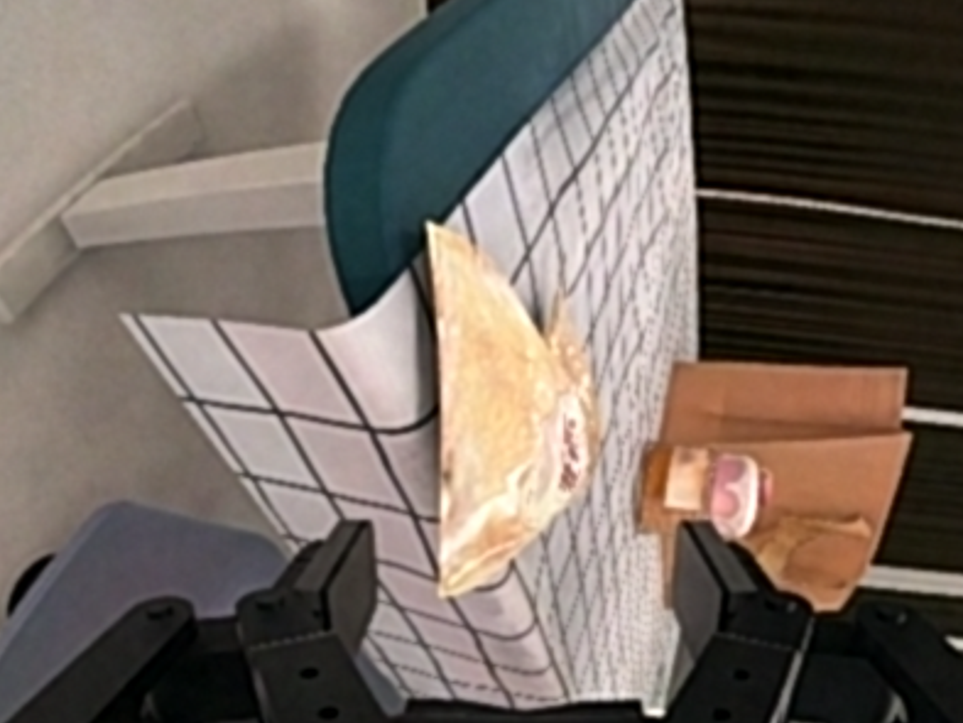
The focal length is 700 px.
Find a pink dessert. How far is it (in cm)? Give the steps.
Location: (755, 486)
Endpoints: (734, 536), (745, 456)
Size in the image = sqrt((745 - 734)^2 + (536 - 456)^2) = 81 px
True size ≈ 7.0 cm
Depth = focal length * true size / size in the image = 700 * 7.0 / 81 = 60.5 cm
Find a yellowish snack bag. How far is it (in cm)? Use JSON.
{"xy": [518, 479], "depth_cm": 22.1}
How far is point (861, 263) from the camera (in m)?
1.121
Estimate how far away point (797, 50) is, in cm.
90.6
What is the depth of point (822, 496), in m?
0.717
